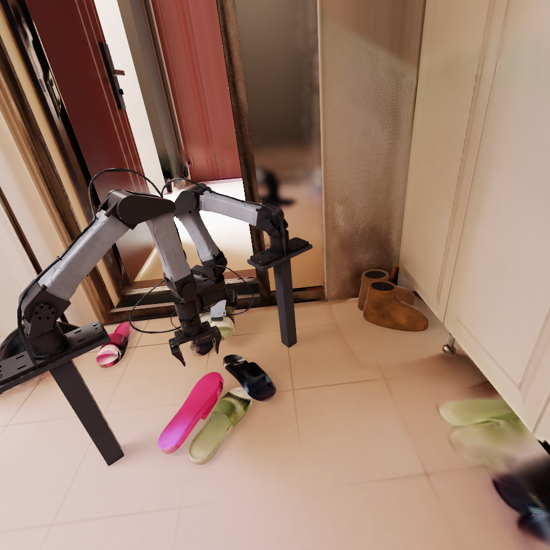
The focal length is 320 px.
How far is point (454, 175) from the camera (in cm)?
90.7
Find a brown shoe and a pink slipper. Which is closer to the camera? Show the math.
Brown shoe: pixel (376, 309), depth ≈ 124.0 cm
Pink slipper: pixel (193, 408), depth ≈ 92.5 cm
Depths: 92.5 < 124.0
Closer: pink slipper
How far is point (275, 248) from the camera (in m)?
1.001
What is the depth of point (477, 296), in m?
0.866
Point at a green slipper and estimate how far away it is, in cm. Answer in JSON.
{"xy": [230, 403], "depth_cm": 94.3}
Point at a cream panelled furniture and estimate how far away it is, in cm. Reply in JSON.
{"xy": [433, 185], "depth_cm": 102.5}
